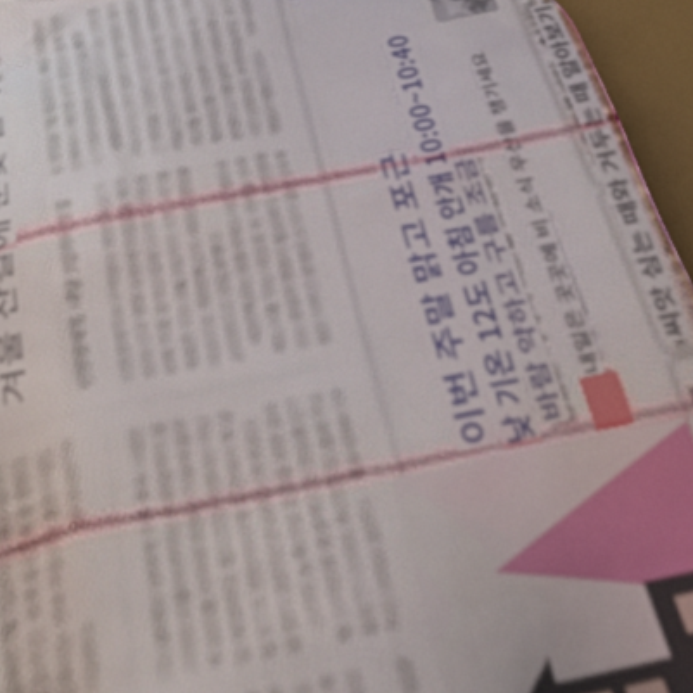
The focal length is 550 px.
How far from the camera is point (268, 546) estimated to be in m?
0.12

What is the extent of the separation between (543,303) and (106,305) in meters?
0.11

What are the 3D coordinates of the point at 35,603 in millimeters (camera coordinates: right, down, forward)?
(-68, 56, 110)

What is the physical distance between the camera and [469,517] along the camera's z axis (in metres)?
0.12

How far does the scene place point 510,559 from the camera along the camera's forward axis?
122 mm

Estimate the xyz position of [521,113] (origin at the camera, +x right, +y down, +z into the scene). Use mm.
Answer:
(45, -61, 155)

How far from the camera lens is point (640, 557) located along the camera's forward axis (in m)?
0.12

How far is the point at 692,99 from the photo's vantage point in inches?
6.99

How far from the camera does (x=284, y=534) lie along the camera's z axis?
118 mm

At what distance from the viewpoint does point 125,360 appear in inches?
4.99

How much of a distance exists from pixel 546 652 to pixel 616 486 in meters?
0.04

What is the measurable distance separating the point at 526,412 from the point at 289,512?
0.06m

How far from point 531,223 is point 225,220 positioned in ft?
0.25

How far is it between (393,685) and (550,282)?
3.84 inches

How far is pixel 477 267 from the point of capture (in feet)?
0.47

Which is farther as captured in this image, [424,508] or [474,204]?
[474,204]

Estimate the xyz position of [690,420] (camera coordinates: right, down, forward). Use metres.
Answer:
(0.076, 0.018, 0.135)

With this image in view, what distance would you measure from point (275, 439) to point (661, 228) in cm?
10.8

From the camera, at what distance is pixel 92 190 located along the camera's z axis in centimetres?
13.9
